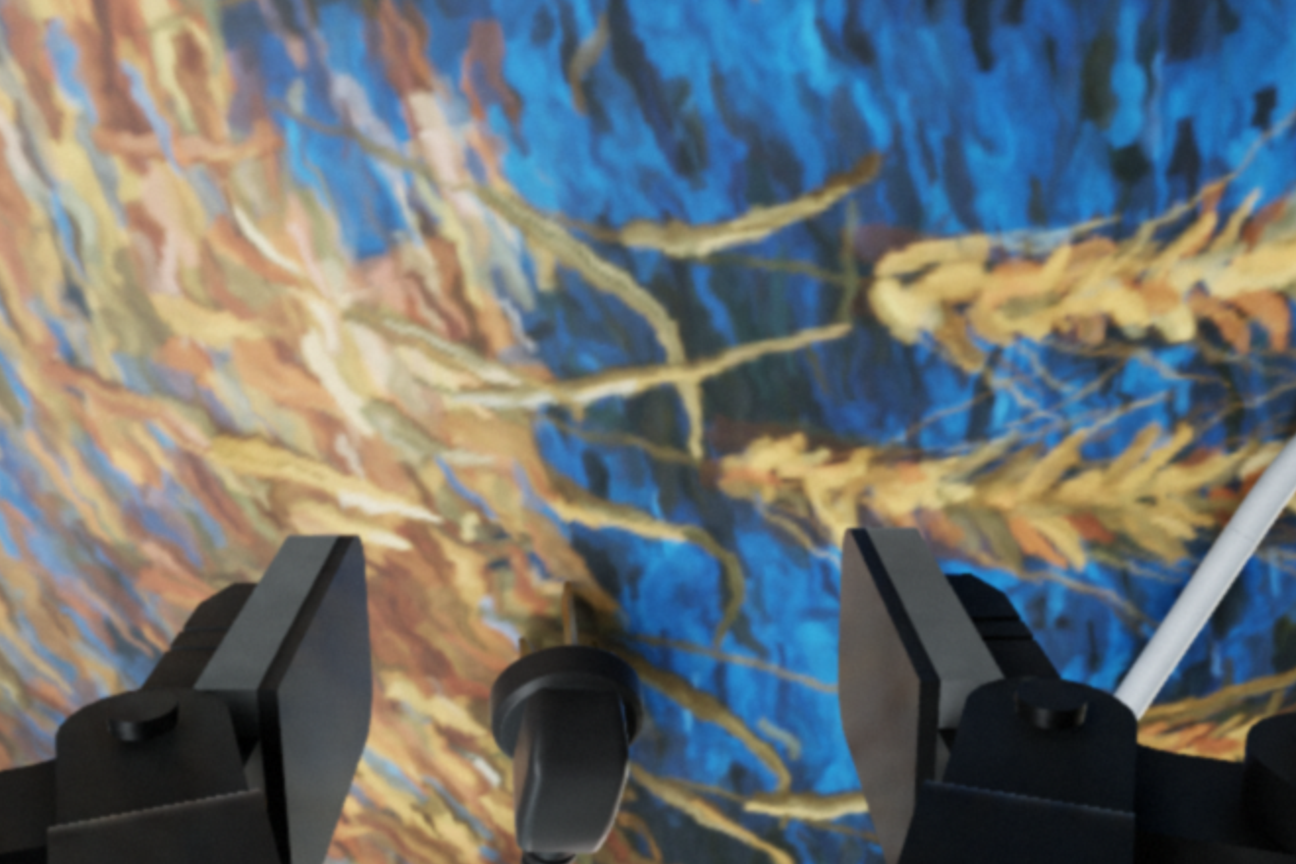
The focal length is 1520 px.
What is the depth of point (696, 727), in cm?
34.9
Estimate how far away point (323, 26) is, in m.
0.277
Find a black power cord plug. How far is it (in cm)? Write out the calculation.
Location: (594, 723)
Endpoints: (504, 754), (639, 732)
Apparent span = √((639 − 504)² + (754 − 732)²) = 137 px
Physical span ≈ 2.9 cm
Depth = focal length × physical span ÷ apparent span = 1520 × 2.9 ÷ 137 = 32.2 cm
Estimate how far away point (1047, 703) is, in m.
0.107
